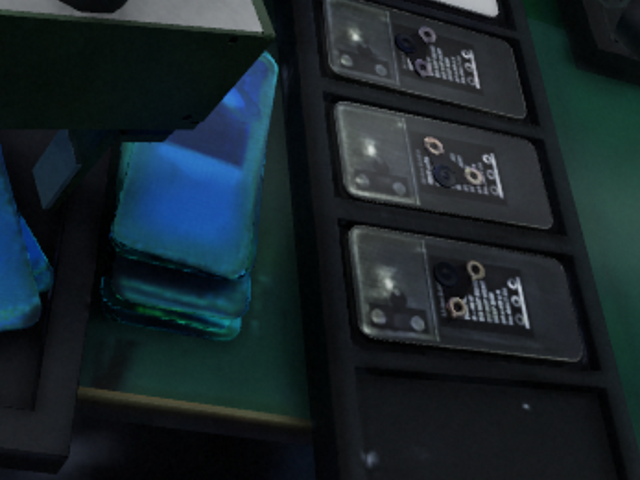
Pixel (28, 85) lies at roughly 0.34 metres from the camera.
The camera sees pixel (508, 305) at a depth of 0.58 metres.
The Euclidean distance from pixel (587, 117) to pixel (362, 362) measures 0.35 metres.
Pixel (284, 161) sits 0.60 metres from the camera.
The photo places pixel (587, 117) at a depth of 0.76 metres.
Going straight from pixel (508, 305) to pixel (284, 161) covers 0.17 metres.
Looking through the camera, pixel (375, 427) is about 0.51 metres away.
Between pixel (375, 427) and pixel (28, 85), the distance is 0.27 metres.
